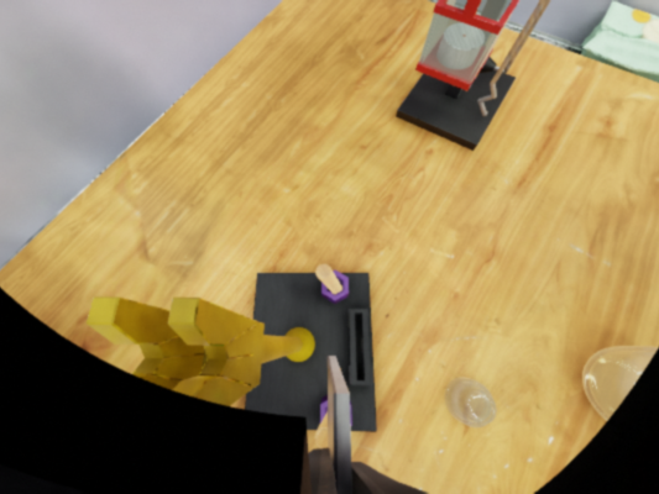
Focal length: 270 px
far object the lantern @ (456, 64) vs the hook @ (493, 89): The hook
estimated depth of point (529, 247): 302 mm
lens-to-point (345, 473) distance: 75 mm
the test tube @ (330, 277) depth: 207 mm
